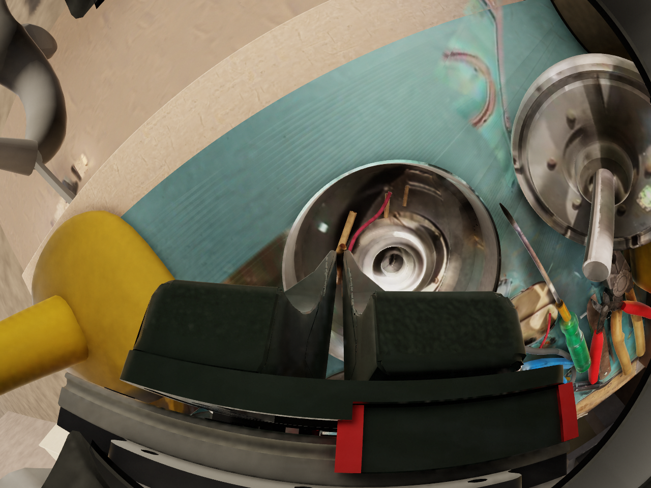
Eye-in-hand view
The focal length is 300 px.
depth to point (x=332, y=38)	16 cm
the green handled screwdriver at pixel (x=576, y=334) depth estimate	18 cm
the green handled screwdriver at pixel (x=576, y=334) → the red handled pliers at pixel (x=644, y=308) length	9 cm
front-most of point (x=138, y=134), point (x=225, y=308)	point (x=225, y=308)
